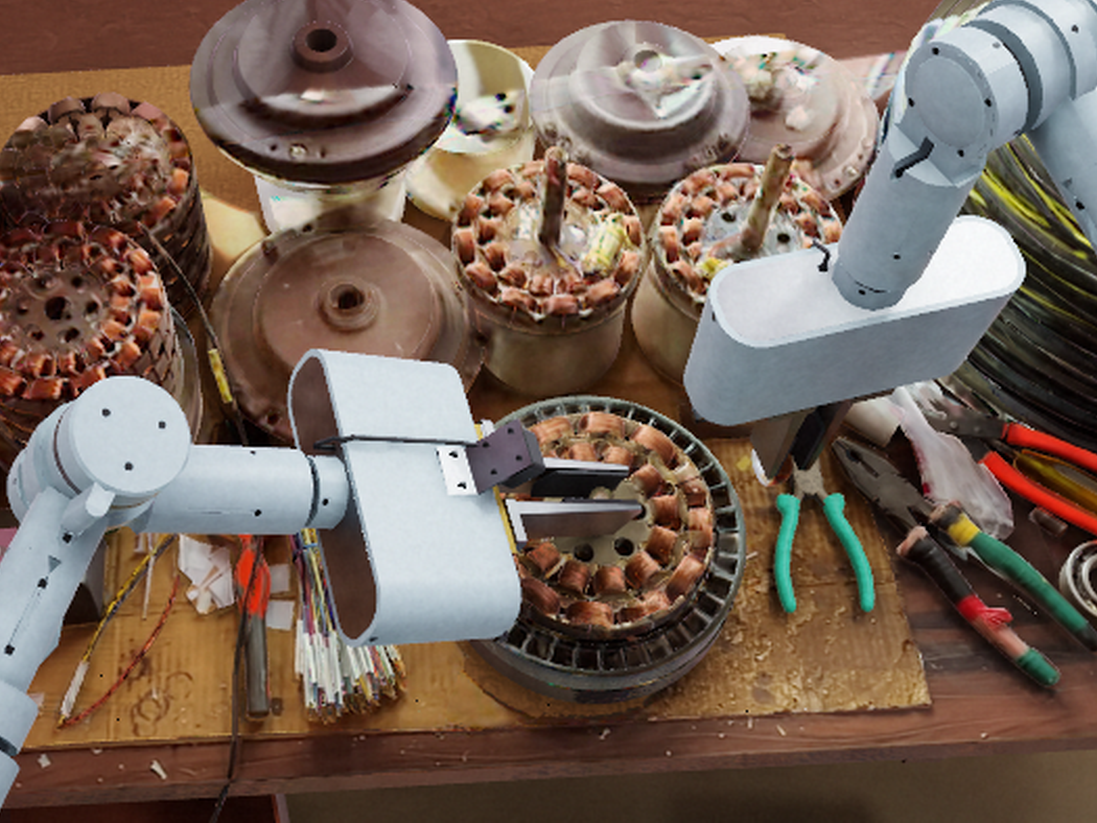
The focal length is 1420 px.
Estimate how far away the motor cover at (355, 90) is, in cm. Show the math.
Physical span: about 16.8 cm
Opposite edges: (190, 90), (459, 90)
Apparent span = 459 - 190 = 269 px
Depth = focal length * physical span / apparent span = 1420 * 16.8 / 269 = 88.7 cm
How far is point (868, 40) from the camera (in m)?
1.115
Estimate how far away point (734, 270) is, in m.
0.687
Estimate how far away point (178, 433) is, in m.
0.585
